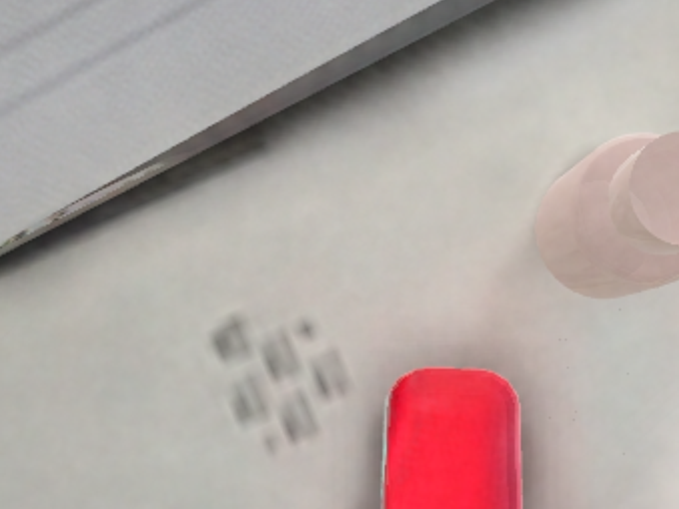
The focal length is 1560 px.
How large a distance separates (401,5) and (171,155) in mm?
40

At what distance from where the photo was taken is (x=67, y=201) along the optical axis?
22.8 cm

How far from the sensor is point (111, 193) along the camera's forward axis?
23.2cm

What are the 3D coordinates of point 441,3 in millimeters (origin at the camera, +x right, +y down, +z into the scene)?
(15, -36, 223)

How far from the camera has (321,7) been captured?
223 mm

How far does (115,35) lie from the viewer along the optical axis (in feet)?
0.743

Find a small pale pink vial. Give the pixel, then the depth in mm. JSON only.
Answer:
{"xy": [649, 209], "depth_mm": 186}

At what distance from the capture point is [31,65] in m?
0.228

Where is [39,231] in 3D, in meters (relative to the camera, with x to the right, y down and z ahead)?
(-0.044, -0.003, 0.233)

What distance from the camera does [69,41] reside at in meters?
0.227

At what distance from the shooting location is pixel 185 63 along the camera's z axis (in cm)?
22.5

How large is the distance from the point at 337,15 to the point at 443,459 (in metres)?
0.065

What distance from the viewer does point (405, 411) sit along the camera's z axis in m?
0.224

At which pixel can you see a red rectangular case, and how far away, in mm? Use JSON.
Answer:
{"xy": [451, 507], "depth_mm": 223}

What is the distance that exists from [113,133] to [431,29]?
0.163 feet

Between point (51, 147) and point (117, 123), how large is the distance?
10mm
